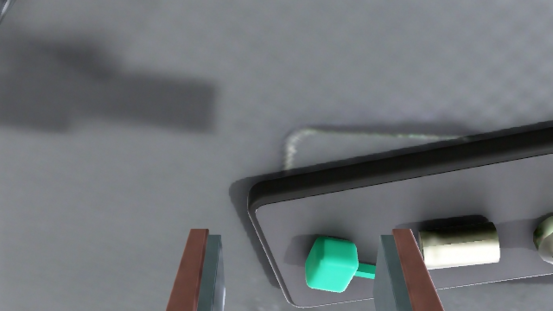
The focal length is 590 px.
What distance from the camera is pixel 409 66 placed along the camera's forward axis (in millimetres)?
176

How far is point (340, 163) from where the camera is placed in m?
0.20

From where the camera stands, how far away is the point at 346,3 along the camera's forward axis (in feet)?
0.53

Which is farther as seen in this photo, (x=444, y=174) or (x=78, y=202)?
(x=78, y=202)

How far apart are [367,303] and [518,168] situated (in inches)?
4.11

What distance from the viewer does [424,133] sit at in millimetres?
195

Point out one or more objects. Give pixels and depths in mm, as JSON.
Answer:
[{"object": "shiny cylinder", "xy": [479, 235], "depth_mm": 201}]

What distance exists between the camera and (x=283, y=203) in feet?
0.66

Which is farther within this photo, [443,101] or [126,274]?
[126,274]

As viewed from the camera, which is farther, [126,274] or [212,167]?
[126,274]

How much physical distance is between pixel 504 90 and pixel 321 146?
0.198 ft

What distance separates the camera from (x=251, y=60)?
17.5 cm

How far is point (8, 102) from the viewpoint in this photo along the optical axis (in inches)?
7.31

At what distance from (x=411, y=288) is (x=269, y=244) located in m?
0.10

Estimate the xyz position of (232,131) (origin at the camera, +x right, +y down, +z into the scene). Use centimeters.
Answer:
(-1.5, -0.8, 19.4)

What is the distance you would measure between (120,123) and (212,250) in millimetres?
79

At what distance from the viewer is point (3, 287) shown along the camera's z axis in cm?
25.6

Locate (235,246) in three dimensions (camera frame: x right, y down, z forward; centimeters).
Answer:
(-1.7, 3.7, 23.7)
